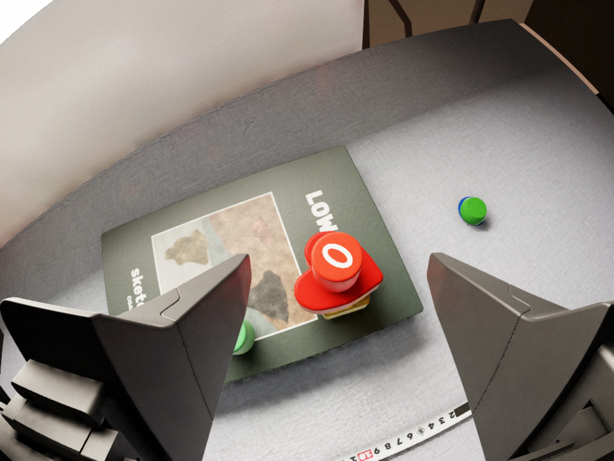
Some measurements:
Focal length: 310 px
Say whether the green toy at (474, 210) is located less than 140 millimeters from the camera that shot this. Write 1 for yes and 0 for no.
0
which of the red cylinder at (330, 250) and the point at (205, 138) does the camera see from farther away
I'd go with the point at (205, 138).
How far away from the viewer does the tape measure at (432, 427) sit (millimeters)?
Depth: 210 millimeters.
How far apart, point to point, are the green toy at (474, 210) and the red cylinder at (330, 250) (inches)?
approx 7.0 inches
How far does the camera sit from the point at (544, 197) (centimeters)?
Estimated at 28.6 centimeters.
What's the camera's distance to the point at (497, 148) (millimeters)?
Roughly 313 millimeters from the viewpoint.
